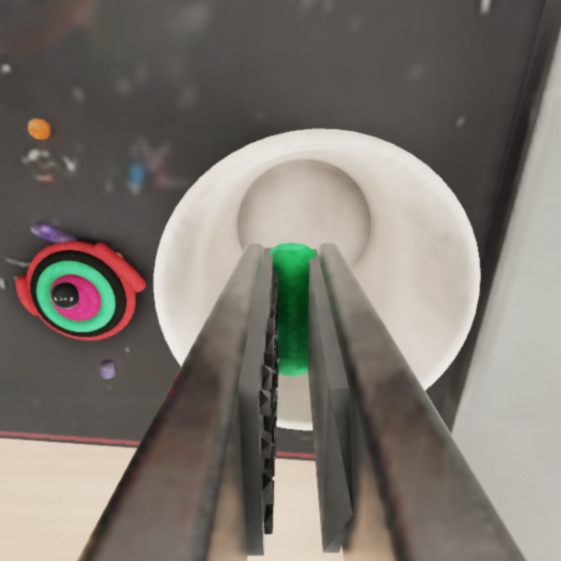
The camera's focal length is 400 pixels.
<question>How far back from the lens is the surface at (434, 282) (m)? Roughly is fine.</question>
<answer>approx. 0.10 m</answer>
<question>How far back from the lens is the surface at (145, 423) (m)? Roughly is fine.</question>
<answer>approx. 0.19 m</answer>
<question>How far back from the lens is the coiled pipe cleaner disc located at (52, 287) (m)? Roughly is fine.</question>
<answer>approx. 0.15 m</answer>
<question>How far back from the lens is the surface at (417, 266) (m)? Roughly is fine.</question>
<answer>approx. 0.11 m</answer>
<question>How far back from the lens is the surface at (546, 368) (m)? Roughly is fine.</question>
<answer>approx. 0.16 m</answer>
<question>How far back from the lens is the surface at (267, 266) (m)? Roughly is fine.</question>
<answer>approx. 0.07 m</answer>
